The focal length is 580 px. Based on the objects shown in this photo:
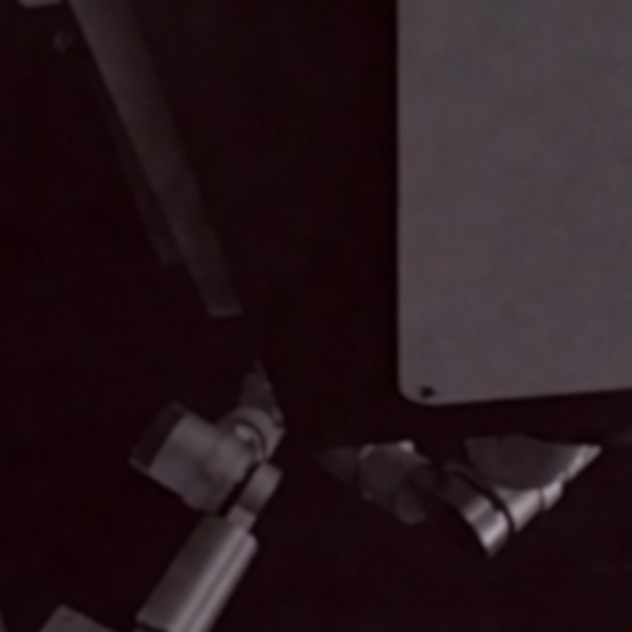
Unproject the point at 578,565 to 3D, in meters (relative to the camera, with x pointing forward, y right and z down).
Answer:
(0.923, 0.460, 0.440)

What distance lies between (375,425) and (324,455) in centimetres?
33.1

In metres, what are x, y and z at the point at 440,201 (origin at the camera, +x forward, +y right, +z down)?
(0.133, 0.027, -0.022)

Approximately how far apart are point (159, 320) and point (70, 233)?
7.59 inches

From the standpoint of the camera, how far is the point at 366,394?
0.197 metres

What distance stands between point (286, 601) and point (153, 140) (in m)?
1.020

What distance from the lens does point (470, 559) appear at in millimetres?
934

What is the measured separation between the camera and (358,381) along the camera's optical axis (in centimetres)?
19.1

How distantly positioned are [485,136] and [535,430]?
0.447ft

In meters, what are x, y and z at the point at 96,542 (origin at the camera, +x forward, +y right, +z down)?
(1.000, -0.404, 0.421)

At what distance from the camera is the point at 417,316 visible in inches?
6.33

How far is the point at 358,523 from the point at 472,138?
930mm

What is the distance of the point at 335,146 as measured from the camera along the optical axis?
0.128 m

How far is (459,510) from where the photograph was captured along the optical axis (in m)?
0.392

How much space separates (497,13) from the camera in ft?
0.346

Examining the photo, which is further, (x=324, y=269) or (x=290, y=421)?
(x=290, y=421)

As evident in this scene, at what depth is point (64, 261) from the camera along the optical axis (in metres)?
1.002

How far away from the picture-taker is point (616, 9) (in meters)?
0.105

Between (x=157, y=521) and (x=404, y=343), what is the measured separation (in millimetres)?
951
